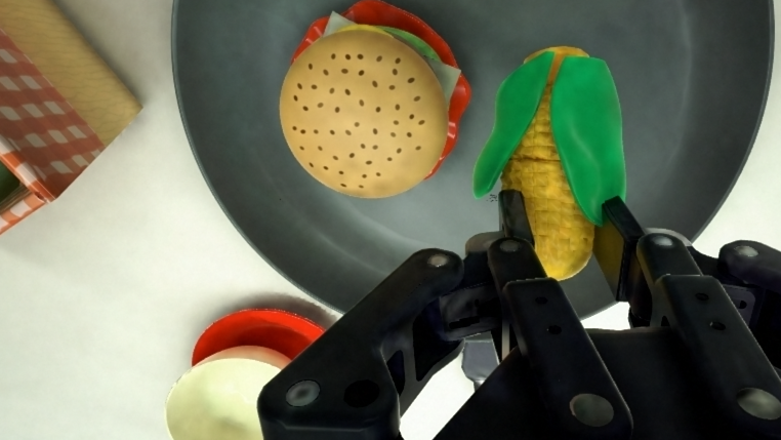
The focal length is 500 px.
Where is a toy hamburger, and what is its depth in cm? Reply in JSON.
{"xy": [376, 107], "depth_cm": 17.7}
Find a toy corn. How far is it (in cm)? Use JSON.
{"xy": [572, 92], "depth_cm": 15.7}
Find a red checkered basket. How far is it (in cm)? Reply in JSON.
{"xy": [37, 93], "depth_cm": 17.9}
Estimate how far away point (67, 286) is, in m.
0.290
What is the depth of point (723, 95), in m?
0.226
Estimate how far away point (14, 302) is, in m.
0.294
